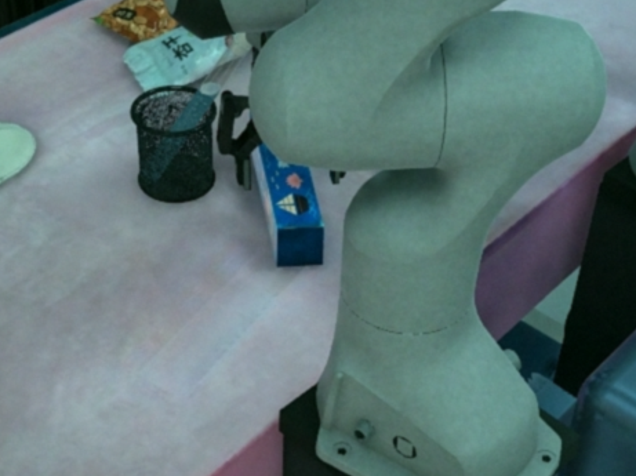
Can you tell how far pixel (228, 236) is from the camera? Measure in m. Roughly is fine. Tell me briefly.
In this image, the depth of pixel (228, 236) is roughly 1.3 m.
Can you tell how far the long cylinder at (207, 95) is from the camera? Measure in m. Roughly is fine. Tell me briefly.
In this image, the depth of the long cylinder at (207, 95) is roughly 1.3 m.
Can you tell how far pixel (14, 255) is from the camera? Measure in m. Roughly is fine. Tell me briefly.
In this image, the depth of pixel (14, 255) is roughly 1.3 m.
